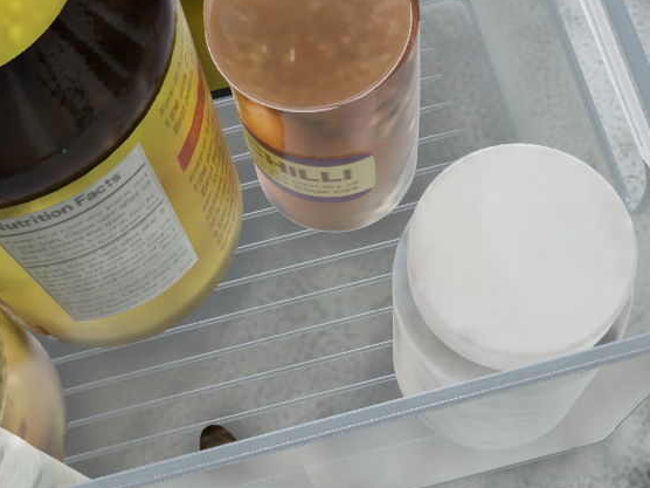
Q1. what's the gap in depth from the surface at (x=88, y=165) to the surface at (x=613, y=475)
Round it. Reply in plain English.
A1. Something like 9 centimetres.

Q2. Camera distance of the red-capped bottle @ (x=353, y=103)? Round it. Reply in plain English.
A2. 26 centimetres, roughly.

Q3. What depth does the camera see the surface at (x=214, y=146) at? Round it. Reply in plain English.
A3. I'd say 29 centimetres.

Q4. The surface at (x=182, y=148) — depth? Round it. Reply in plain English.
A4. About 26 centimetres from the camera.

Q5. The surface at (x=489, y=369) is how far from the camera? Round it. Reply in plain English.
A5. The surface at (x=489, y=369) sits about 25 centimetres away.

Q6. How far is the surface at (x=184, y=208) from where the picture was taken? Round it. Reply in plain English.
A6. Looks like 28 centimetres.

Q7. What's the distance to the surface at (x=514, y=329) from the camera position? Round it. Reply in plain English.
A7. Around 23 centimetres.

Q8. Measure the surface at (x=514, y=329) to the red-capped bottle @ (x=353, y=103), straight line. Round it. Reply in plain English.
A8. Close to 7 centimetres.

